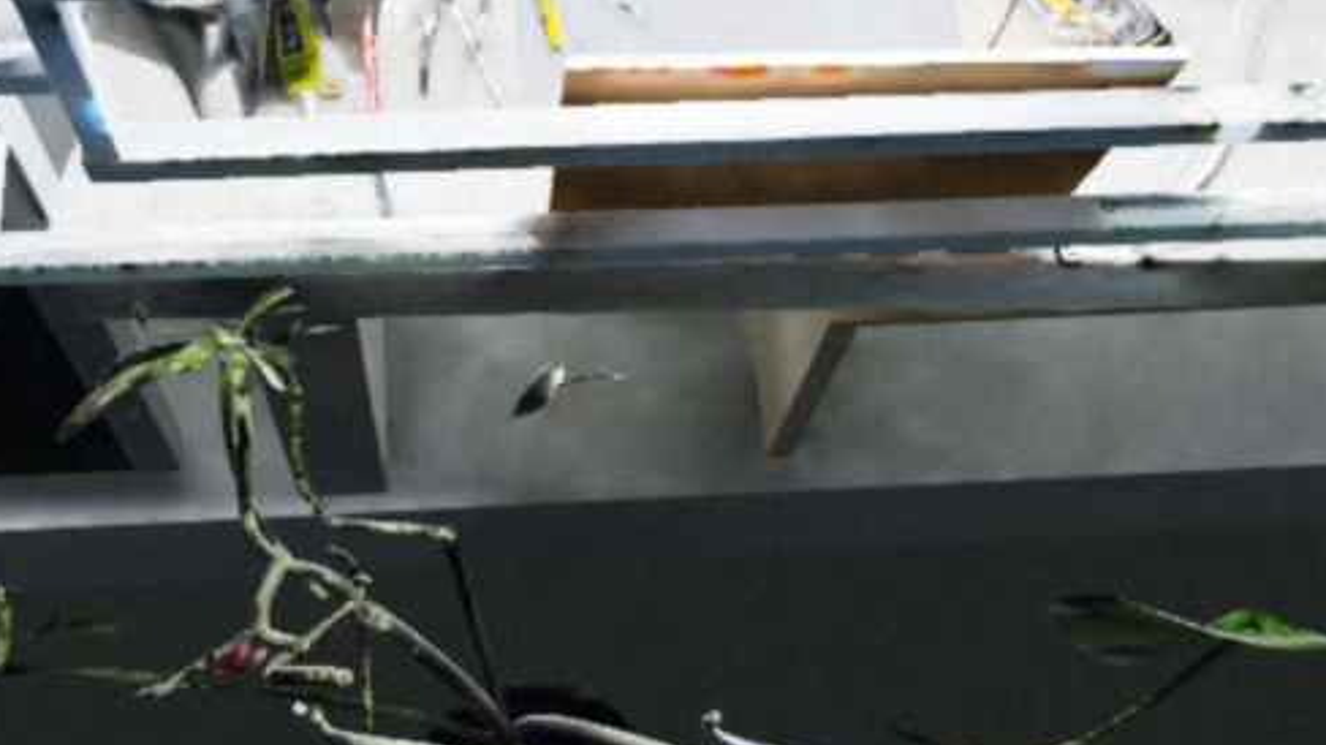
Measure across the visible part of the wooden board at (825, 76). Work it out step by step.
Real size ~ 37.6 cm
Edges: (562, 81), (1178, 70)
Size in pixels = sqrt((1178 - 562)**2 + (81 - 70)**2) = 616 px
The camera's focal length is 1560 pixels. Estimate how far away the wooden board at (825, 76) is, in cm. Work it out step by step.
Depth = focal length * real size / size in pixels = 1560 * 37.6 / 616 = 95.2 cm
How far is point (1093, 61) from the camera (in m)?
0.934
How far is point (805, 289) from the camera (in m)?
1.270
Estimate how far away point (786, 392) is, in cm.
164.6
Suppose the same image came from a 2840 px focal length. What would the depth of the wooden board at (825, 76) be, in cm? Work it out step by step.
Depth = focal length * real size / size in pixels = 2840 * 37.6 / 616 = 173.4 cm
